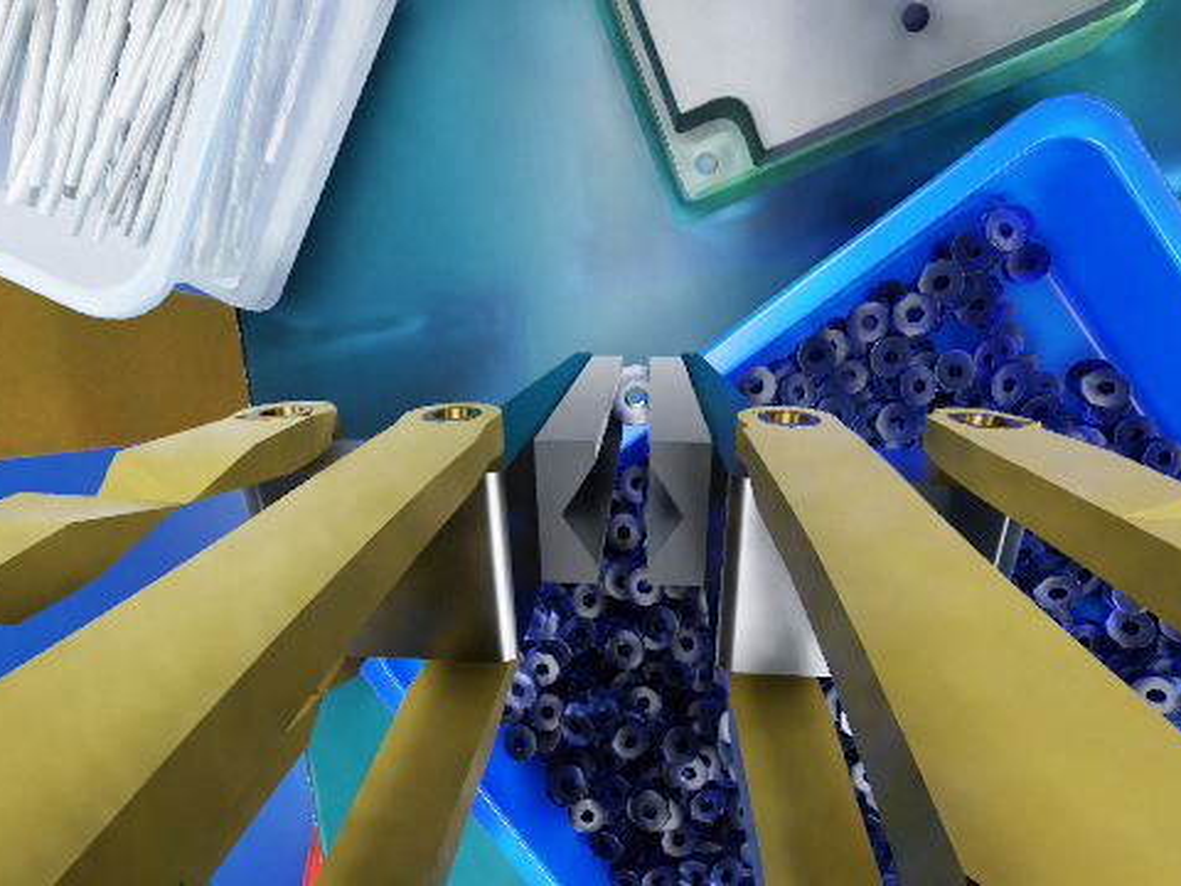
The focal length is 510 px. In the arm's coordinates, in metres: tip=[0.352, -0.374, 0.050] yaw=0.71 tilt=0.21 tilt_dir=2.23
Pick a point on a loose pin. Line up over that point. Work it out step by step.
Loose pin: pixel (75, 163)
Where the gripper would land: (639, 393)
Gap right in the picture ≈ -0.189 m
Gap up in the picture ≈ 0.077 m
Picture right, in the arm's axes = (cos(yaw), sin(yaw)) = (cos(0.71), sin(0.71)) = (0.758, 0.652)
Picture up, in the arm's axes = (-sin(yaw), cos(yaw)) = (-0.652, 0.758)
Move = gap right × picture right + gap up × picture up = -0.189 × (0.758, 0.652) + 0.077 × (-0.652, 0.758) = (-0.193, -0.065) m
Target = tip + move = (0.352, -0.374) + (-0.193, -0.065) = (0.159, -0.439) m
Distance to move = √((-0.193)² + (-0.065)²) = 0.204 m
Lined up to begin with (within 0.02 m)? 0.204 ≥ 0.02, so no
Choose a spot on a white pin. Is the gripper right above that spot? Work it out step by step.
White pin: pixel (11, 40)
Where the gripper would land: (639, 393)
Gap right in the picture ≈ -0.198 m
Gap up in the picture ≈ 0.111 m
Picture right, in the arm's axes = (cos(yaw), sin(yaw)) = (cos(0.71), sin(0.71)) = (0.758, 0.652)
Picture up, in the arm's axes = (-sin(yaw), cos(yaw)) = (-0.652, 0.758)
Move = gap right × picture right + gap up × picture up = -0.198 × (0.758, 0.652) + 0.111 × (-0.652, 0.758) = (-0.222, -0.045) m
Target = tip + move = (0.352, -0.374) + (-0.222, -0.045) = (0.130, -0.419) m
Distance to move = √((-0.222)² + (-0.045)²) = 0.227 m
Lined up (within 0.02 m)? 0.227 ≥ 0.02, so no
